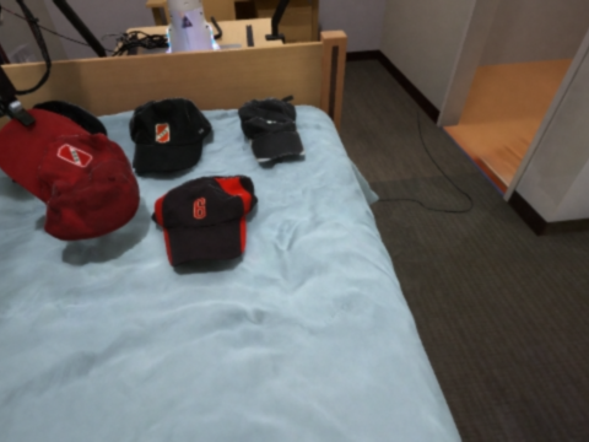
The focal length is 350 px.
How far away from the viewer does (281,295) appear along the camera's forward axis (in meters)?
0.591

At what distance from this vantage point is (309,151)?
0.902 meters

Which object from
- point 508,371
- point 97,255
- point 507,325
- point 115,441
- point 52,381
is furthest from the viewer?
point 507,325

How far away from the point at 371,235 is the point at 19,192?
0.789 m

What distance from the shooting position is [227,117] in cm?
99.8

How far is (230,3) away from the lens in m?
2.162

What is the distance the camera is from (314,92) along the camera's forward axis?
1.080 metres

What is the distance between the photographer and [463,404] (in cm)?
121.1

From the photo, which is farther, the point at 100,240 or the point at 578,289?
the point at 578,289

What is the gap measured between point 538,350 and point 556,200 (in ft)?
2.332

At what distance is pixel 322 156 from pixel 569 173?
1.322 metres

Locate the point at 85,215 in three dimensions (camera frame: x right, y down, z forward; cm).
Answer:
(-35.4, -1.0, 57.7)

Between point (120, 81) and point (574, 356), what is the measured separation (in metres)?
1.783

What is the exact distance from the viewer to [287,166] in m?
0.832

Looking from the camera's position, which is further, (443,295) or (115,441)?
(443,295)

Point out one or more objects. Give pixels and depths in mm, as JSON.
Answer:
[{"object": "black cap", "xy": [160, 134], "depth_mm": 861}, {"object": "red cap", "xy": [77, 187], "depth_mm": 584}]

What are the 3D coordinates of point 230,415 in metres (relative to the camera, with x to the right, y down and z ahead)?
(-0.081, 0.241, 0.435)

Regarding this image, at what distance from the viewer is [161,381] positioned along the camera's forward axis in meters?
0.476
